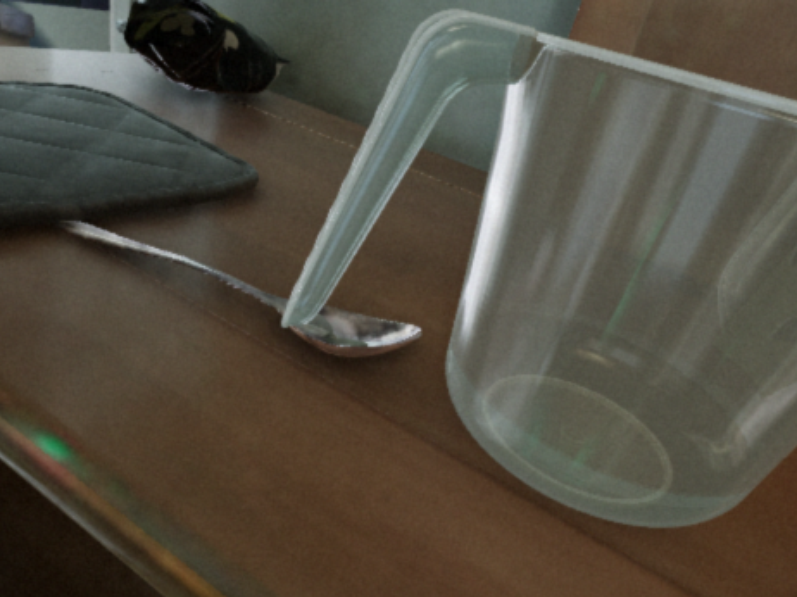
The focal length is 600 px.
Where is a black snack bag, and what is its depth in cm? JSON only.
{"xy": [190, 40], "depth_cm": 63.6}
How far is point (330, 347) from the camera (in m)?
0.22
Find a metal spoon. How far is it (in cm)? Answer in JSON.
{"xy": [378, 339], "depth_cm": 23.6}
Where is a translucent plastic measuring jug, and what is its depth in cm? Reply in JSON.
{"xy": [621, 194], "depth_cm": 13.2}
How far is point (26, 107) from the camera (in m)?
0.38
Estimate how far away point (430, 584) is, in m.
0.15
